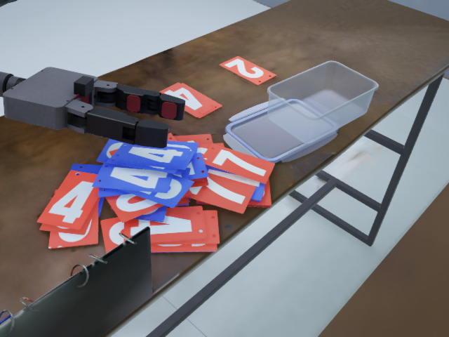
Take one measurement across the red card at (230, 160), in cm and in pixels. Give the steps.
Physical size: about 14.0 cm
Edge pixels: (204, 152), (270, 173)
Apparent size = sqrt((270 - 204)^2 + (173 - 152)^2) = 69 px
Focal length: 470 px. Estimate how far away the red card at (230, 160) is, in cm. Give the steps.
Depth = focal length * physical size / apparent size = 470 * 14.0 / 69 = 95.4 cm
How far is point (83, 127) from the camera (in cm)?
83.8
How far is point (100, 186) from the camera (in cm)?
84.9
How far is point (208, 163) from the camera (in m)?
0.926
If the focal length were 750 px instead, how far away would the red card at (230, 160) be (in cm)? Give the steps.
Depth = focal length * physical size / apparent size = 750 * 14.0 / 69 = 152.2 cm
